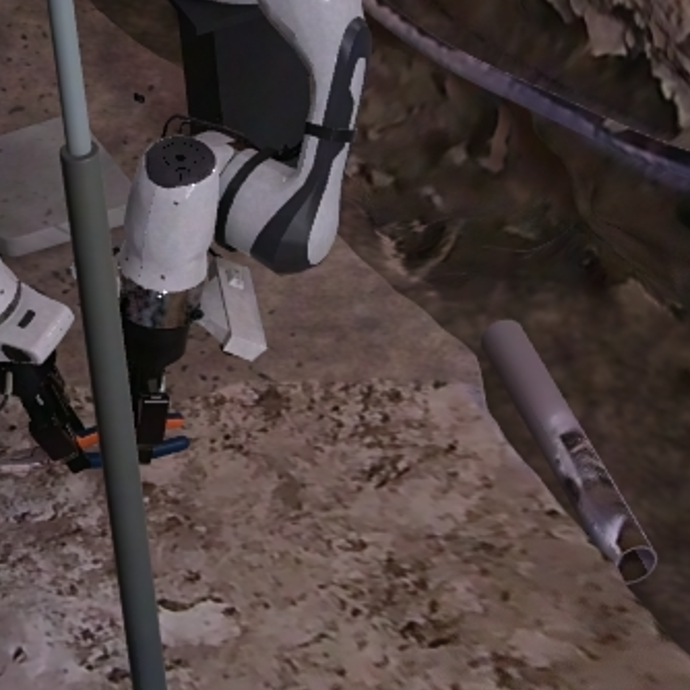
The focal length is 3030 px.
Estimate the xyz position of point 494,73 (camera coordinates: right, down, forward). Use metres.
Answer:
(0.201, -0.365, 4.073)

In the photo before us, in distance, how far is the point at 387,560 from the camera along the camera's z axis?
315.8 centimetres

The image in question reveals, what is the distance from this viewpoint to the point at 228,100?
3547 millimetres

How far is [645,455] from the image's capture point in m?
4.001

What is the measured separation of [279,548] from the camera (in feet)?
10.435

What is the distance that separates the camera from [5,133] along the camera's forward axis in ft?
12.421

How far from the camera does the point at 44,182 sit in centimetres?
365.3

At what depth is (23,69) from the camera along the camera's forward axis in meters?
3.893

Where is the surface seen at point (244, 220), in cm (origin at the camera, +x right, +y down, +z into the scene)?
(-9.7, -12.2, 296.3)

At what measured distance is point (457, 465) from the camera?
326.7 cm

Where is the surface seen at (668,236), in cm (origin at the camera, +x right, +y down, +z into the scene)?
(43.2, -14.5, 404.4)

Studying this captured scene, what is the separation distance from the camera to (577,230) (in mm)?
4193

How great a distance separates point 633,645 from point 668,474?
0.962 meters
